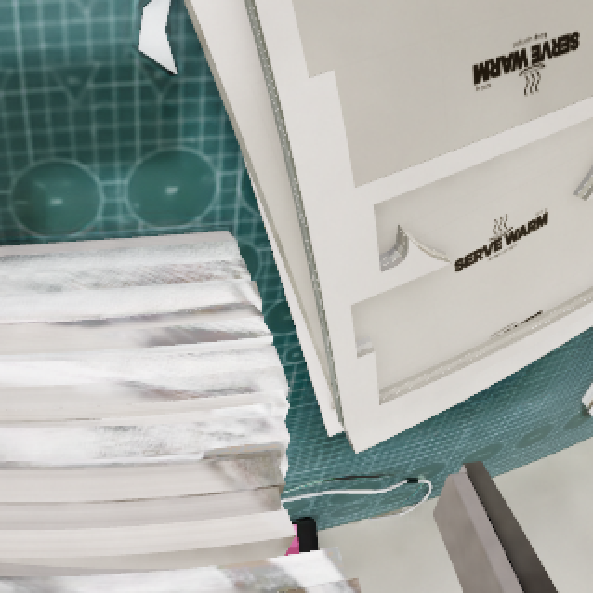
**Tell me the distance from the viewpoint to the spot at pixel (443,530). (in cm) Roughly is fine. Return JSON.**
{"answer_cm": 9}

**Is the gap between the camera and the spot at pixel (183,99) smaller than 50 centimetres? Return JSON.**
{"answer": true}

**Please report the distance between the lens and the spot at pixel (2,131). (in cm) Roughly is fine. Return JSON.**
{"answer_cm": 23}

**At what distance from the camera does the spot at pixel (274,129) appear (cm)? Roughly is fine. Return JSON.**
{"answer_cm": 26}

